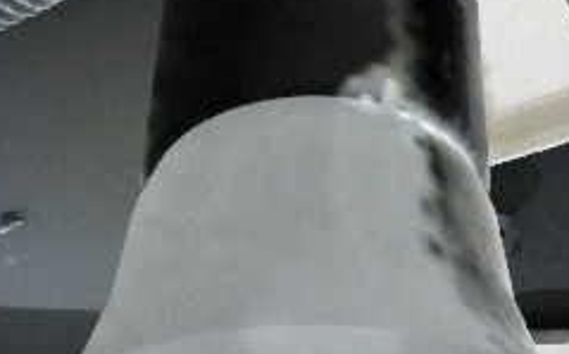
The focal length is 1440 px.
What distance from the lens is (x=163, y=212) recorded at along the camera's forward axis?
12.3 cm

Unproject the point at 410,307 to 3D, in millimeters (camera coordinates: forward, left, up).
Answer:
(107, -9, -10)

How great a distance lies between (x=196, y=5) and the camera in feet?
0.456

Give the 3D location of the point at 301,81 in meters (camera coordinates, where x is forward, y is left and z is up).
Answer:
(0.127, -0.001, 0.008)

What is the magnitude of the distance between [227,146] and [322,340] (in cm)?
2.9

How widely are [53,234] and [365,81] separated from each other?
0.271 m

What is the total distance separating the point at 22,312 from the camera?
41.9 centimetres

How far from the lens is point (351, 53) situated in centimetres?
12.9

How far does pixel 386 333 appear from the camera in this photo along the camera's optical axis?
0.332 ft

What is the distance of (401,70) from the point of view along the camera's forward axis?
0.424 feet

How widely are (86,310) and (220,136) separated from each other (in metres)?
0.299

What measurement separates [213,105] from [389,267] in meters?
0.027

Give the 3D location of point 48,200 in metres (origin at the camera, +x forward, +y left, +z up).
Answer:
(0.376, 0.061, -0.006)

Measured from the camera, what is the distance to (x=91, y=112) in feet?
1.140

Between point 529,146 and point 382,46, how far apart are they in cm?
21.5

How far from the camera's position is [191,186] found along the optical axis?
0.402 ft

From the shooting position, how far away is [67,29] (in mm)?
325
